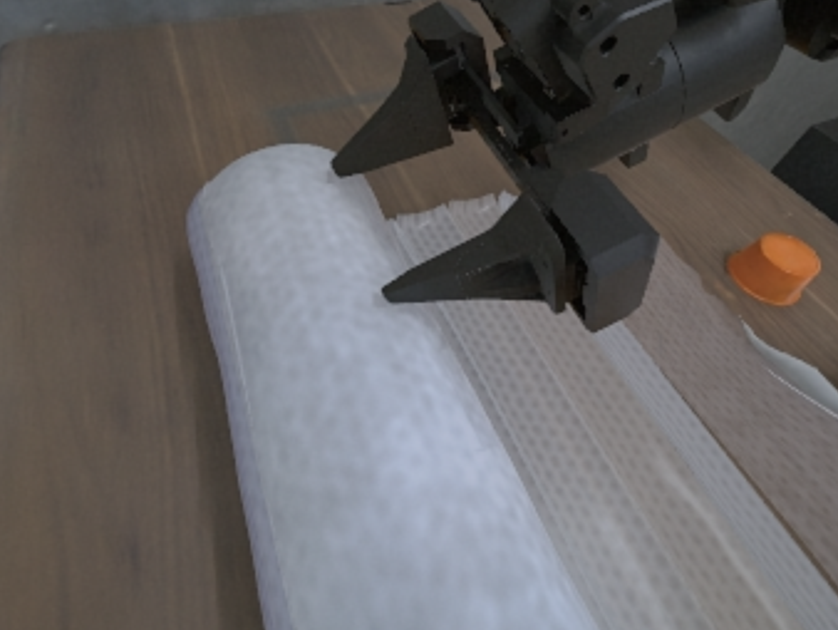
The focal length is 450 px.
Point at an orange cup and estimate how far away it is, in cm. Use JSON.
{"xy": [784, 276], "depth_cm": 36.7}
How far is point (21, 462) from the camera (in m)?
0.26
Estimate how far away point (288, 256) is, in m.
0.22
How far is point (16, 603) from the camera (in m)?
0.22
